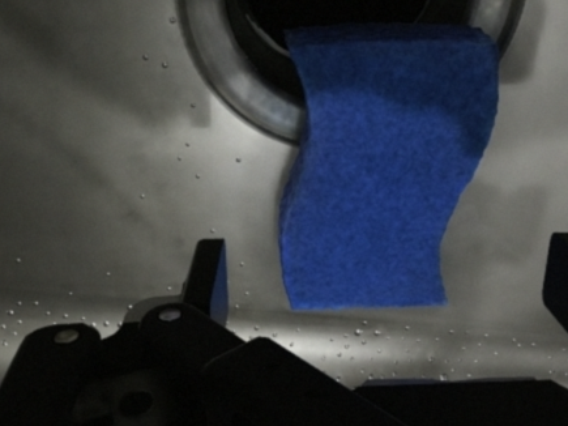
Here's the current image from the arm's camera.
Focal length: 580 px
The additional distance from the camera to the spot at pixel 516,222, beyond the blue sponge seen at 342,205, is 3.3 cm.
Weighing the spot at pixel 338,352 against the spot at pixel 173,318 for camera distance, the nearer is the spot at pixel 173,318.
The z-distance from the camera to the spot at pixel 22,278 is 25.4 cm.
